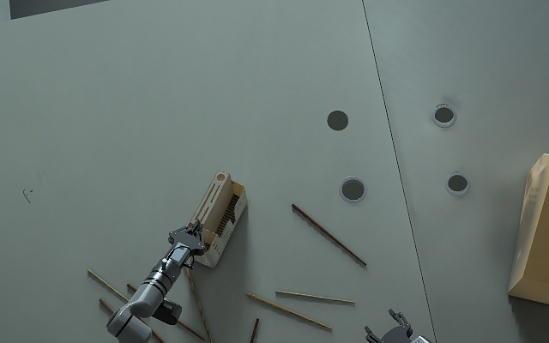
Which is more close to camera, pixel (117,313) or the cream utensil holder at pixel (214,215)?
Pixel (117,313)
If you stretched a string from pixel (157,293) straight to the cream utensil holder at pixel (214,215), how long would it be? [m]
0.38m
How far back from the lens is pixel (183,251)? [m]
1.93m
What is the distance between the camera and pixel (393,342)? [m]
1.93m
